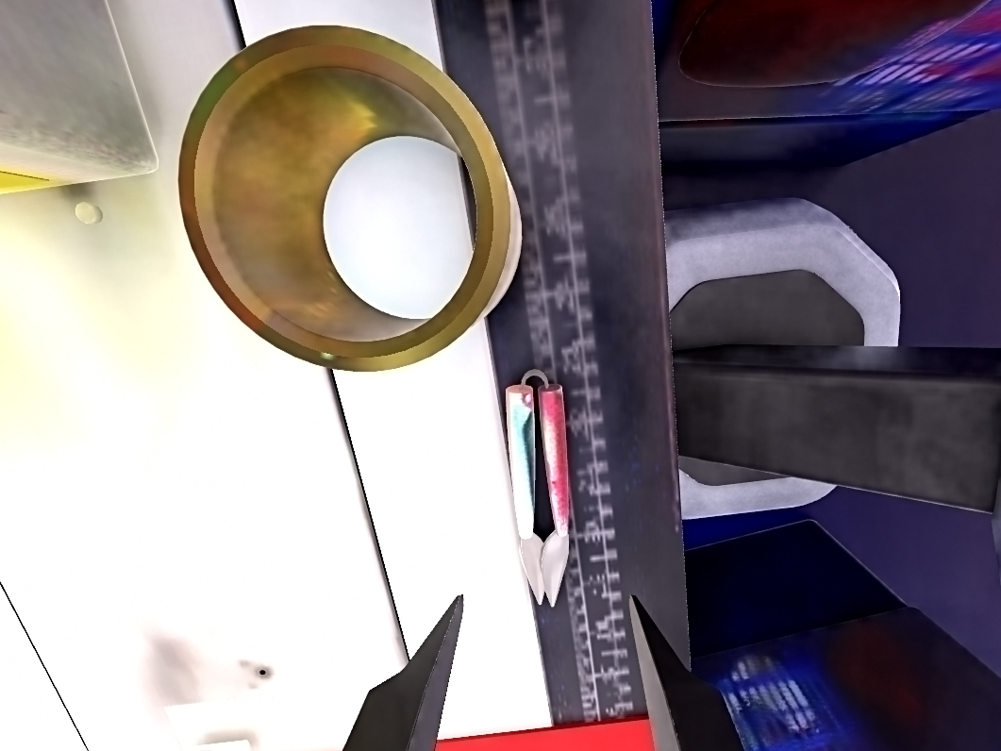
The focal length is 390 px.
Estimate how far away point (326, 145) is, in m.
0.12
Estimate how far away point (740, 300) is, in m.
0.54
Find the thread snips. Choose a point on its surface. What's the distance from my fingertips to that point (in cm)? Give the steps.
Where the fingertips would meet: at (546, 598), depth ~ 11.8 cm
Thread snips: at (520, 398), depth ~ 14.0 cm
Forward = object depth - fingertip depth = 14.0 - 11.8 = 2.2 cm
Right of the fingertips ~ -1.0 cm
Down from the fingertips ~ -5.8 cm
Total distance = sqrt(forward**2 + right**2 + down**2) = sqrt(2.2**2 + (-1.0)**2 + (-5.8)**2) = 6.3 cm
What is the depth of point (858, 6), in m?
0.27
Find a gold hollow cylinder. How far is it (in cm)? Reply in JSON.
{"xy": [282, 286], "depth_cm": 10.7}
